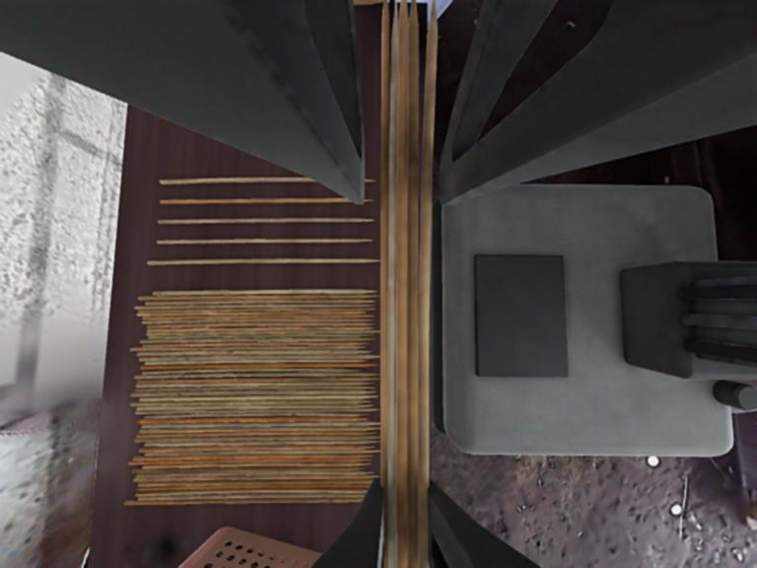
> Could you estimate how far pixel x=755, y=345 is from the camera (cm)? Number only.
27.6
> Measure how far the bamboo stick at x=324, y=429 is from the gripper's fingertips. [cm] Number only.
17.4
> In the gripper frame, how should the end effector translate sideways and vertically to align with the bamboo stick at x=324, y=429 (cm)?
left 6.0; down 6.0
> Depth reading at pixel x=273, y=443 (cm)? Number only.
24.1
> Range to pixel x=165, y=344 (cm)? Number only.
24.7
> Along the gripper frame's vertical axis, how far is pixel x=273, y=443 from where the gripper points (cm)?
down 7.3
